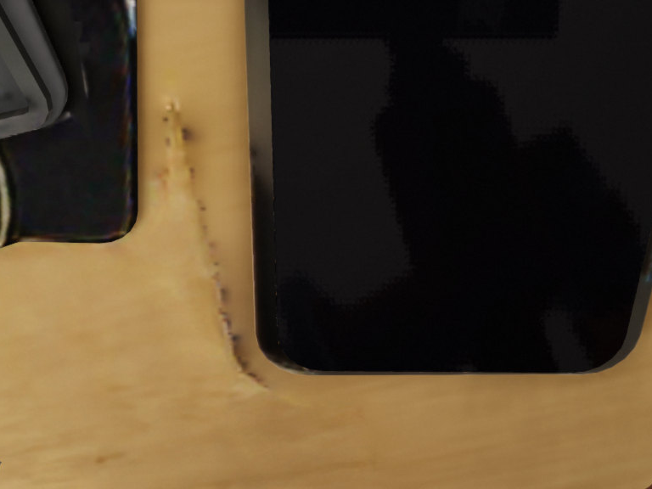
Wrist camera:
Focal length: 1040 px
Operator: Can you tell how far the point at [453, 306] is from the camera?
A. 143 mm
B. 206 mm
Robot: B.
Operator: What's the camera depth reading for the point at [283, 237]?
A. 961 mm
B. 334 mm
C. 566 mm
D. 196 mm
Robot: D.
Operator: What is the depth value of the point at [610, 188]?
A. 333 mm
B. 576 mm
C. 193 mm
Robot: C.
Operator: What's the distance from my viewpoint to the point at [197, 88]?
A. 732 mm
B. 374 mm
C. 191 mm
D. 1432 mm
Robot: C.
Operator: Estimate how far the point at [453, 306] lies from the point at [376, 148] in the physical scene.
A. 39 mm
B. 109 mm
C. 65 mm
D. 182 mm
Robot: A.
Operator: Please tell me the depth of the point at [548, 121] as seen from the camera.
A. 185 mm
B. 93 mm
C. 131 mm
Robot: A.
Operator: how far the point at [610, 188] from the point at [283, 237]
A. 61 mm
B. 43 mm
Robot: A.
